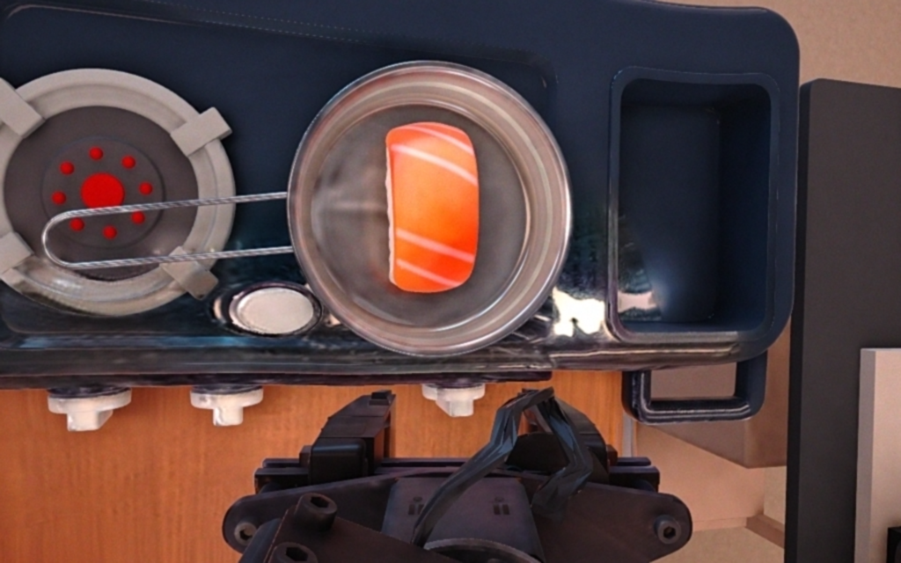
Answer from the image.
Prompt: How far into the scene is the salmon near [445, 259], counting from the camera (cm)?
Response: Close to 20.8 centimetres.

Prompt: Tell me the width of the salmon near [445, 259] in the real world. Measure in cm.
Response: Around 3.2 centimetres across.

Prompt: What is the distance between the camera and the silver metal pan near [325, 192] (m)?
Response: Around 0.224 metres.

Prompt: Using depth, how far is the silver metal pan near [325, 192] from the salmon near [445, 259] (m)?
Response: Roughly 0.052 metres.

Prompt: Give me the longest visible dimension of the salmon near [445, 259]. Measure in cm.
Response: I'd guess 5.8 centimetres.

